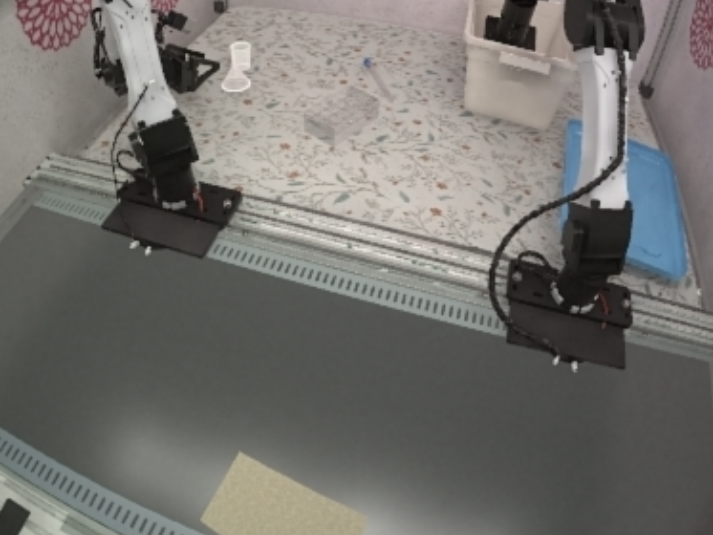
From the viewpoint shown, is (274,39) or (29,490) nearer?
(29,490)

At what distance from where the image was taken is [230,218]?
2.389 ft

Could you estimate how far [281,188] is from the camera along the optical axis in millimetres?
792

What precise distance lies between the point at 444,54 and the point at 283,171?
0.56 meters

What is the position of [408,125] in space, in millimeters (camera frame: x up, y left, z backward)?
(264, -101, -923)

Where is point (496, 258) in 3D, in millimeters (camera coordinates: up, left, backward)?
(9, -174, -617)

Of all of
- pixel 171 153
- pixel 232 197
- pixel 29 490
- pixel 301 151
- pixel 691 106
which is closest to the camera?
pixel 29 490

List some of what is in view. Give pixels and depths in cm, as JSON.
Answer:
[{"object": "clear test tube rack", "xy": [341, 119], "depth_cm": 84.5}]

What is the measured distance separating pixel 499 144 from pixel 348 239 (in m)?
0.38

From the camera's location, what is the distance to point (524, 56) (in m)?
0.81

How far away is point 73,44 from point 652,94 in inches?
54.15

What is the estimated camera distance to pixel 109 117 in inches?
37.37

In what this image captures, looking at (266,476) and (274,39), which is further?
(274,39)

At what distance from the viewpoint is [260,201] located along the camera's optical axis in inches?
30.42

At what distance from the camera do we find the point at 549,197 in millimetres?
830

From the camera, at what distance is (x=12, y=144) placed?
70.9cm

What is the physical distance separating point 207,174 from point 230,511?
536mm

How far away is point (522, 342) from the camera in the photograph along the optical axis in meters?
0.64
